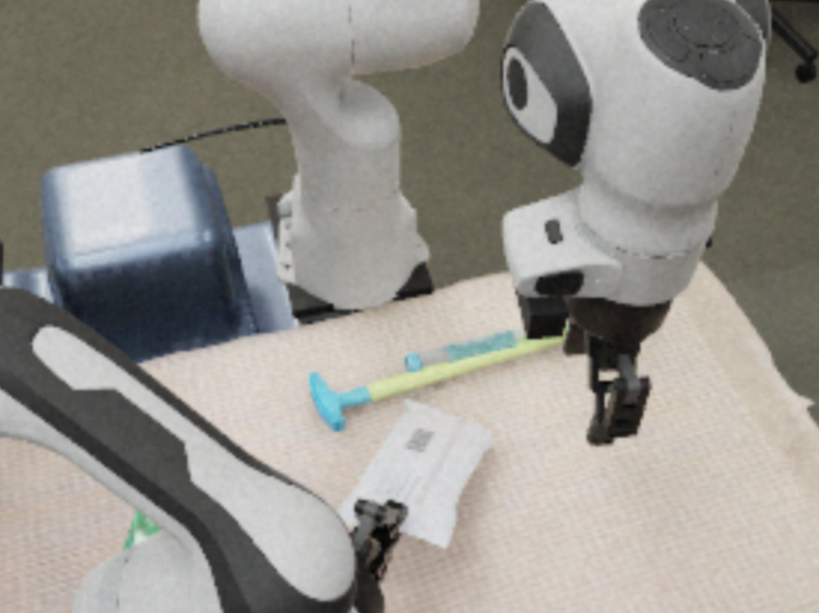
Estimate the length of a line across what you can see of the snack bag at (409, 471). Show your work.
Real size ≈ 8.5 cm
Opposite edges: (375, 456), (458, 493)
Apparent size = √((458 − 375)² + (493 − 456)²) = 91 px
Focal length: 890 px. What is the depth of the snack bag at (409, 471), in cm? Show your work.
Distance = focal length × real size / apparent size = 890 × 8.5 / 91 = 83.1 cm
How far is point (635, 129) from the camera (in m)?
0.493
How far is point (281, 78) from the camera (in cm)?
80.6
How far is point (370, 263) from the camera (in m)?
1.012
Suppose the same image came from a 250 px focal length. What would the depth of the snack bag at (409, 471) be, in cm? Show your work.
Distance = focal length × real size / apparent size = 250 × 8.5 / 91 = 23.4 cm
